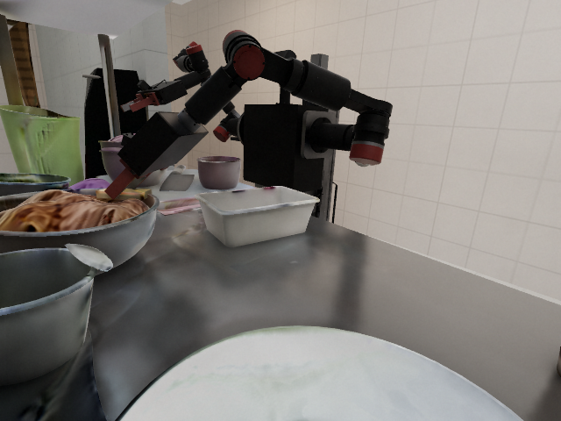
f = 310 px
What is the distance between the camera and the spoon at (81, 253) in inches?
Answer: approximately 12.3 inches
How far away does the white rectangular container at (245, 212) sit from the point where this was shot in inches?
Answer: approximately 20.5 inches
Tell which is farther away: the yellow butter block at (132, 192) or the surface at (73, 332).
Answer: the yellow butter block at (132, 192)
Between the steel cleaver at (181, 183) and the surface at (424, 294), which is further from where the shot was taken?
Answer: the steel cleaver at (181, 183)
